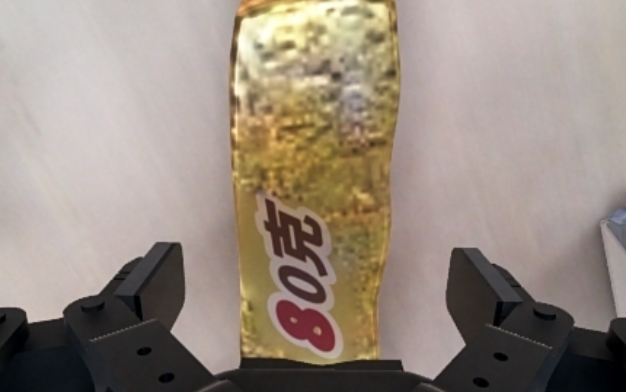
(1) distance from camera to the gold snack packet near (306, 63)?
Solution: 6.1 inches
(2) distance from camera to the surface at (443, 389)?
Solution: 2.8 inches
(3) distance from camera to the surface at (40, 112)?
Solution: 7.9 inches
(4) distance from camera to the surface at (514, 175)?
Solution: 8.3 inches
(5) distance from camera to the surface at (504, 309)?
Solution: 4.4 inches
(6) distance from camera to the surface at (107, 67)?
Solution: 7.7 inches
